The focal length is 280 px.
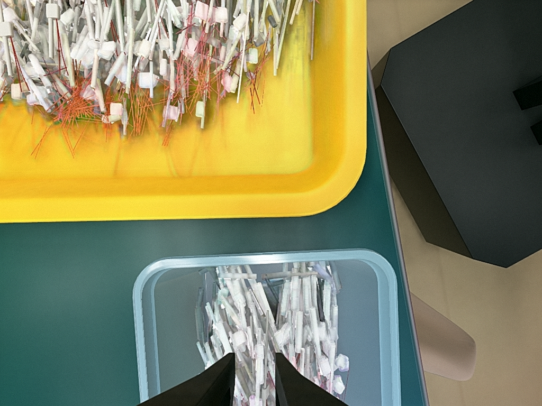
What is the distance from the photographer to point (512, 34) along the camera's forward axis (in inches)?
25.73

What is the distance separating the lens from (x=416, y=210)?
83.7 centimetres

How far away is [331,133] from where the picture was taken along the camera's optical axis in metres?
0.158

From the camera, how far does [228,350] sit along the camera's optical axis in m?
0.163

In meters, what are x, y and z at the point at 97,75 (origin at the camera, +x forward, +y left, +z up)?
(0.157, 0.097, 0.071)

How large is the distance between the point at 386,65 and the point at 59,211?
71.6 cm

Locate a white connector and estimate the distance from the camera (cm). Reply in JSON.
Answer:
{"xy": [265, 395], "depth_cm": 16.5}

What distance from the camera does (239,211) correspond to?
0.489 ft

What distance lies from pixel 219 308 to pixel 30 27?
19.9 cm

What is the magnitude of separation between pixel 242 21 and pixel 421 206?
788mm

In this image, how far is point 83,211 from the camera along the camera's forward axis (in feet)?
0.490

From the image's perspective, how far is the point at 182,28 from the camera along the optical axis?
0.158 m

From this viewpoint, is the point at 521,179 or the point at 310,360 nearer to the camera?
the point at 310,360

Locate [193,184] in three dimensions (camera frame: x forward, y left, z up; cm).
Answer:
(16.4, 4.5, 1.1)

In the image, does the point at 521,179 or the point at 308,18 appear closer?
the point at 308,18

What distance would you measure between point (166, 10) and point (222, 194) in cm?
10.7

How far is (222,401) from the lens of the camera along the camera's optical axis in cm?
11.1

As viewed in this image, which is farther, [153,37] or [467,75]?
[467,75]
